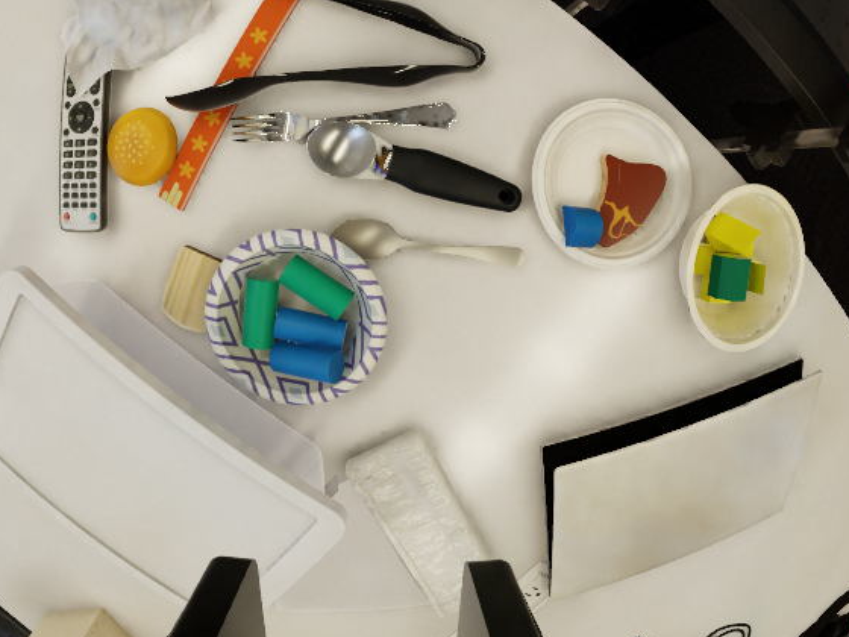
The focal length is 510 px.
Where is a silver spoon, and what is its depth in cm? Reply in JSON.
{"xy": [373, 244], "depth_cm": 43.2}
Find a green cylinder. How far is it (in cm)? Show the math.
Location: (307, 275)
Opposite edges: (286, 267), (347, 307)
Span in the image = sqrt((347 - 286)**2 + (307 - 267)**2) = 73 px
Actual span ~ 5.8 cm
Distance from the camera = focal length * actual span / span in the image = 510 * 5.8 / 73 = 40.5 cm
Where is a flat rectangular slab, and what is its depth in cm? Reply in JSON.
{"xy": [726, 467], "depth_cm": 43.0}
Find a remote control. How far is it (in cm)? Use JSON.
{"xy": [82, 144], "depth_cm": 39.7}
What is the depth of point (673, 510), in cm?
44.1
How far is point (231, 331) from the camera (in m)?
0.419
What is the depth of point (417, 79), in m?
0.391
